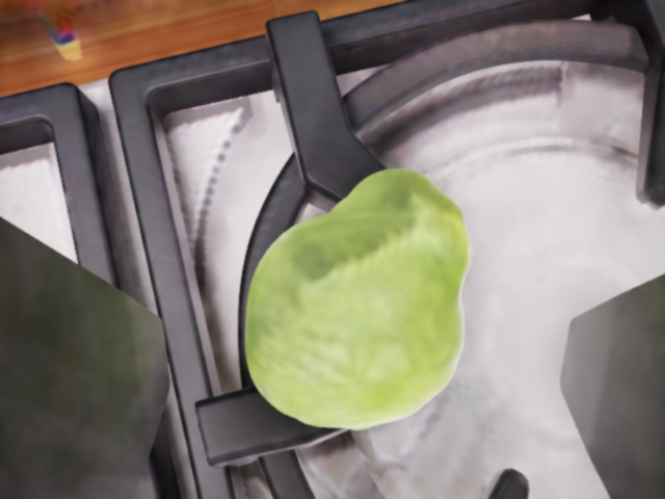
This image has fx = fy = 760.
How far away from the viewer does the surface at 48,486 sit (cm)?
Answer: That's 6.6 centimeters.
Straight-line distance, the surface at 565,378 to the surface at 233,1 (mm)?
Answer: Close to 109 millimeters.
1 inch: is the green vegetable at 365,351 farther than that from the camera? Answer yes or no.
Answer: Yes.
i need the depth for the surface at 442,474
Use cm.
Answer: Roughly 12.7 centimeters from the viewpoint.
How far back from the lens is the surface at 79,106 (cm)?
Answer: It's roughly 13.7 centimeters from the lens.
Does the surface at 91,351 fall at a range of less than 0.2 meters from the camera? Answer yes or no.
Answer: Yes.
